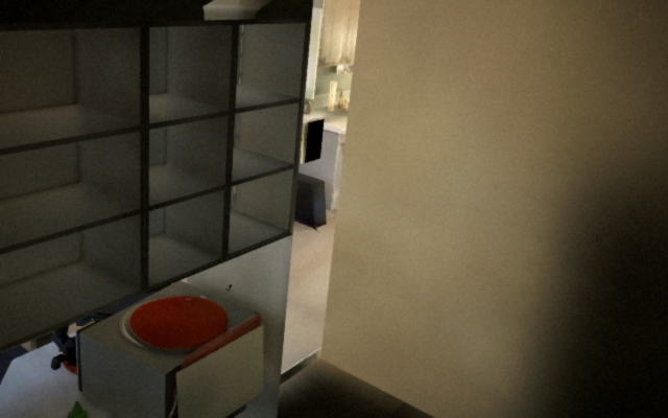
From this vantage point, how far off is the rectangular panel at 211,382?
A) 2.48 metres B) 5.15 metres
A)
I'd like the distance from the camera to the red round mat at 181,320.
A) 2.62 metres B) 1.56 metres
A)
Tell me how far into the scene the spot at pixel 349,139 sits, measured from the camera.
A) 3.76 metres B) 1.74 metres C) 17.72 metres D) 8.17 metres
A)
